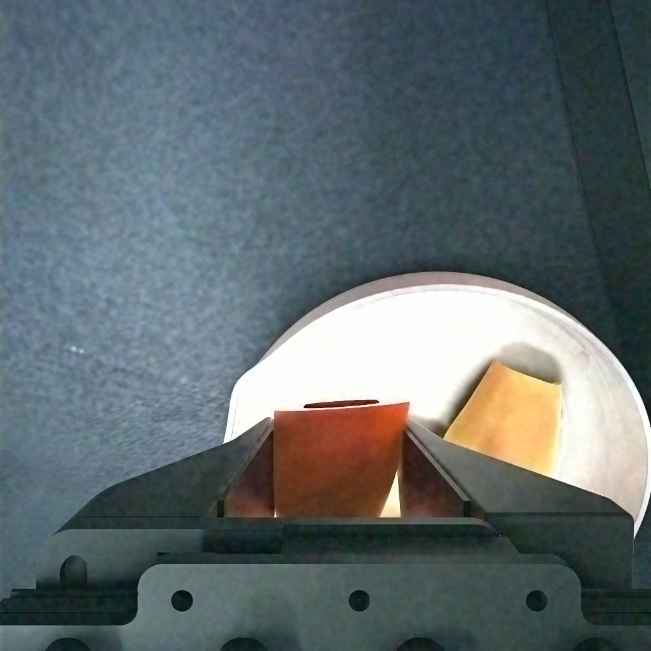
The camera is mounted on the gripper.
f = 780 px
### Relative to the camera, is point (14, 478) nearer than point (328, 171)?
No

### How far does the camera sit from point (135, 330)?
22.9 centimeters

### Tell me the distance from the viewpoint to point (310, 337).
22.2 centimeters

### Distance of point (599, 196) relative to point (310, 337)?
8.8 centimeters

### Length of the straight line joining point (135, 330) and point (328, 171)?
7.4 centimeters

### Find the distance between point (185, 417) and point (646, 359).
14.0 centimeters

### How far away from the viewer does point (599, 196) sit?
21.3 centimeters

